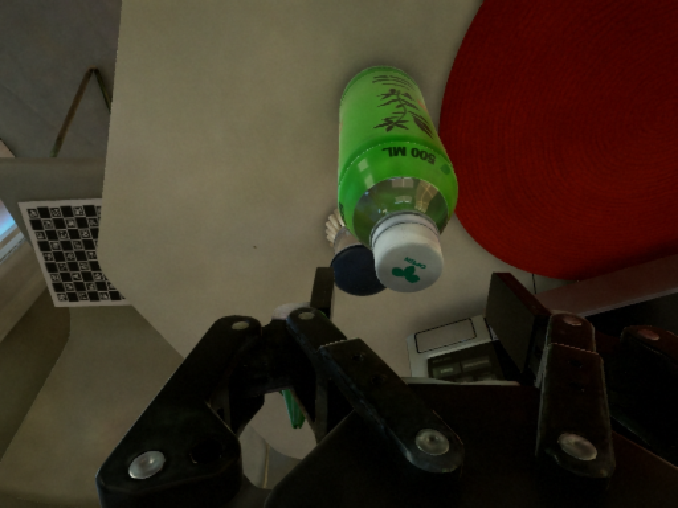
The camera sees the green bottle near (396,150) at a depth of 20 centimeters.
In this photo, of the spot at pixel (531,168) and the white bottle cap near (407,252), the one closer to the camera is the white bottle cap near (407,252).
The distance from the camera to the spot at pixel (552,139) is 35 centimeters.
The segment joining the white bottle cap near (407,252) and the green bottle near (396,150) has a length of 6 centimeters.
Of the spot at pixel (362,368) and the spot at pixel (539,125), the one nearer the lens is the spot at pixel (362,368).
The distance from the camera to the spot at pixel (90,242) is 71 centimeters.
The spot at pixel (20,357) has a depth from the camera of 86 centimeters.
